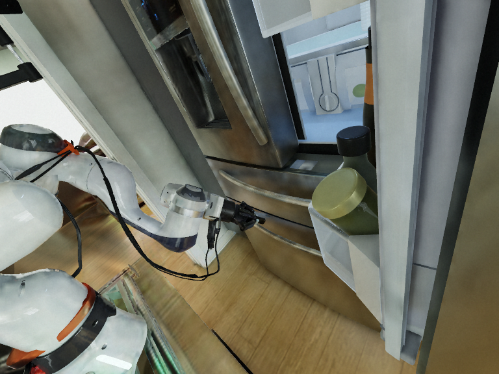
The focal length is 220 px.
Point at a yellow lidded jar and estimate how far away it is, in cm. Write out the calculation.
Pixel: (349, 197)
Edges: (335, 225), (368, 185)
Span in the image = √((368 − 335)² + (225 − 185)²) = 52 px
Actual span ≈ 4.6 cm
Distance from the camera = focal length × actual span / span in the image = 220 × 4.6 / 52 = 19.5 cm
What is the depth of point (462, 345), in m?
0.109
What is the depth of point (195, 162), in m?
1.284
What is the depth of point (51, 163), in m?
0.536
